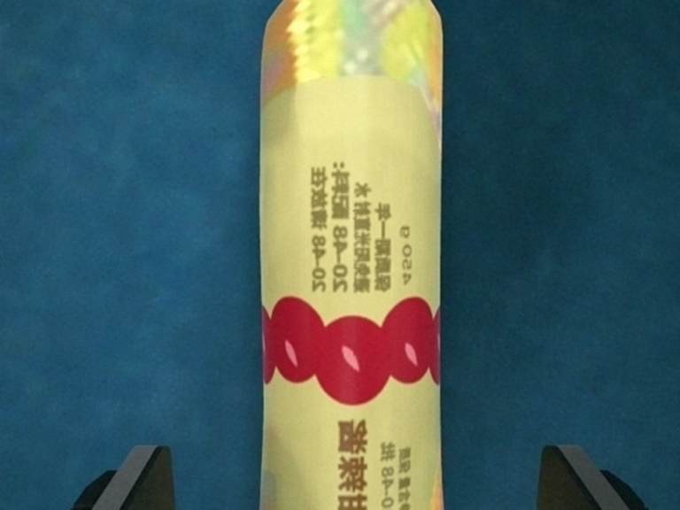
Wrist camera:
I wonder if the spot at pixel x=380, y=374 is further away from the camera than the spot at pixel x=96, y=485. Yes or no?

Yes.

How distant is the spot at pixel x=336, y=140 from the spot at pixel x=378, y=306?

5.1 centimeters.

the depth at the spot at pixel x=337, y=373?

15.0 centimeters.

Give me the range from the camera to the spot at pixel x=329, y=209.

14.8 centimeters.

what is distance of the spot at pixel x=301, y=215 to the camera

15.1 centimeters.

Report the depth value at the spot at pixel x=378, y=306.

14.9 centimeters.

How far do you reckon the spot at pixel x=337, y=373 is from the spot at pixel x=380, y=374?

1.3 centimeters.

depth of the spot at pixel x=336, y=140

14.7 centimeters.

